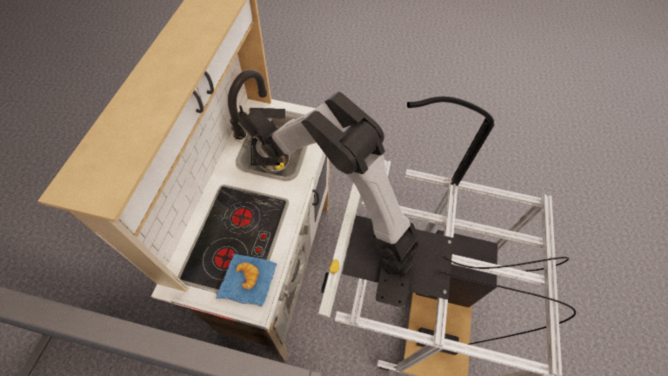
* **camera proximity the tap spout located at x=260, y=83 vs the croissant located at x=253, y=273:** The croissant
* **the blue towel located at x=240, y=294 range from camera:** 0.89 m
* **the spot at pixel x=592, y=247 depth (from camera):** 1.69 m
